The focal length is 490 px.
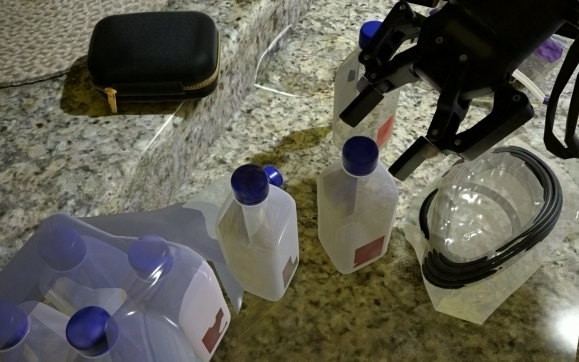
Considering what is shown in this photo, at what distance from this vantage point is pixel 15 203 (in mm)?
467

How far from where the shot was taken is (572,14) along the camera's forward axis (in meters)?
0.330

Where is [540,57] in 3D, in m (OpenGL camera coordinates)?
(0.336, 0.165, -0.650)

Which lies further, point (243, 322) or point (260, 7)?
point (260, 7)

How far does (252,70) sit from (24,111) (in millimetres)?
295

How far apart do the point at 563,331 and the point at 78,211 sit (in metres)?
0.487

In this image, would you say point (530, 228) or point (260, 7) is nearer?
point (530, 228)

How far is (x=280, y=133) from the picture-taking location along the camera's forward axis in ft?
2.152

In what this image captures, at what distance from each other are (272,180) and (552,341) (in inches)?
13.02

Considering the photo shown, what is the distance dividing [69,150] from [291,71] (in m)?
0.345

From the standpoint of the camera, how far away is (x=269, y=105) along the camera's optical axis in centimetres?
68.8

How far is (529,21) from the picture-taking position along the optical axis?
1.078ft

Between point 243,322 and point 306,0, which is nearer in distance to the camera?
point 243,322

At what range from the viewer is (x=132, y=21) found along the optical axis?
526 mm

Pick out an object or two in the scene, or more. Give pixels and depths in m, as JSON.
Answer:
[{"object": "bagged black cable", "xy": [515, 201], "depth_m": 0.538}, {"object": "translucent bottle", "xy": [351, 212], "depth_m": 0.426}, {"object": "black case", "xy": [132, 55], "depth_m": 0.494}]

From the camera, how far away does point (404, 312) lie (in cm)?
50.4

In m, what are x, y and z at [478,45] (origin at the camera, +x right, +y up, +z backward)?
(0.138, 0.098, -0.355)

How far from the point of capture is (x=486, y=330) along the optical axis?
49.0 centimetres
